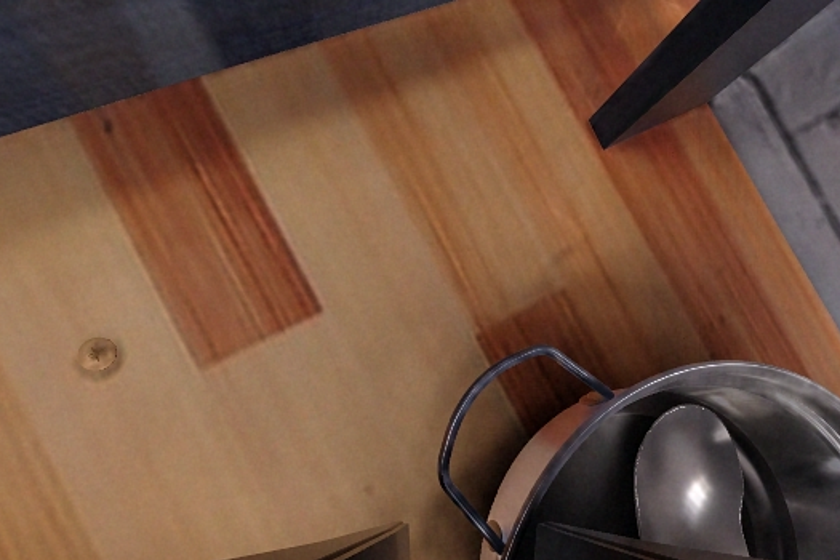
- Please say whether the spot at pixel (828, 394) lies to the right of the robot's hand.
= Yes.
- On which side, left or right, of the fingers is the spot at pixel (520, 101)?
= right
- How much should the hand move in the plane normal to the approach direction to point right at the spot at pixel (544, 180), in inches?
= right by 0.9, up by 2.9
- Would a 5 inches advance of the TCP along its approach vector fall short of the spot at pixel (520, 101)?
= No.
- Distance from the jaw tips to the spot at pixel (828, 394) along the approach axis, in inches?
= 0.3
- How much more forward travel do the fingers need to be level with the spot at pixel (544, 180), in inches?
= 2.1
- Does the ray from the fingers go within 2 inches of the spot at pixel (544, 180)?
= No.
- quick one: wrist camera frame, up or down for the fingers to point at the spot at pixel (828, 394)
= up
